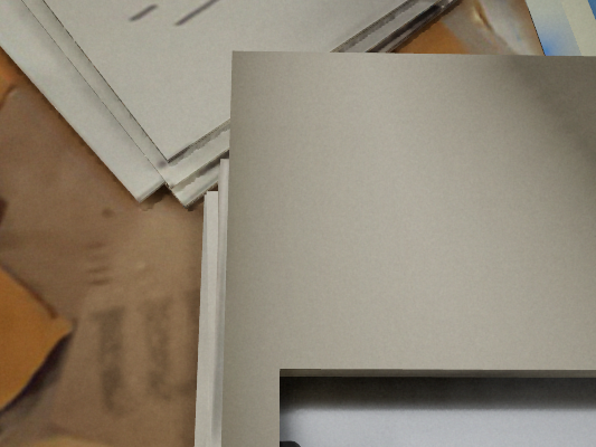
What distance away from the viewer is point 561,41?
26.7 centimetres

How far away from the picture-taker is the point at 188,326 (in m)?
0.226

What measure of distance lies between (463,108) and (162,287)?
0.463 feet

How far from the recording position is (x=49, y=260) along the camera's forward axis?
23.1 cm

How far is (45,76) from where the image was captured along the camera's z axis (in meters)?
0.246

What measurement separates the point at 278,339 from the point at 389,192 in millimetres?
33

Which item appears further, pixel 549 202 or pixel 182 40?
pixel 182 40

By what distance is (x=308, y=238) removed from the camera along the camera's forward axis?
0.370 ft

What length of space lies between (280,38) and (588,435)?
0.181m

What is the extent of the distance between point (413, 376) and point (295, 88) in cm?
5.8

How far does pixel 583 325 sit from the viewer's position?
0.111 m

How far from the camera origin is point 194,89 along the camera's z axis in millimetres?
241

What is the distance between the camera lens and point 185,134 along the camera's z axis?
23.5 centimetres

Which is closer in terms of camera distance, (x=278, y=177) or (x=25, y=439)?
(x=278, y=177)

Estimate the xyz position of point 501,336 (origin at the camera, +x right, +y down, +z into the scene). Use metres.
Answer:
(0.034, 0.019, 0.109)

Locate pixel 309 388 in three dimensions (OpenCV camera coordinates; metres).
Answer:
(0.002, 0.031, 0.120)

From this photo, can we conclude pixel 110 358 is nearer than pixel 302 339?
No
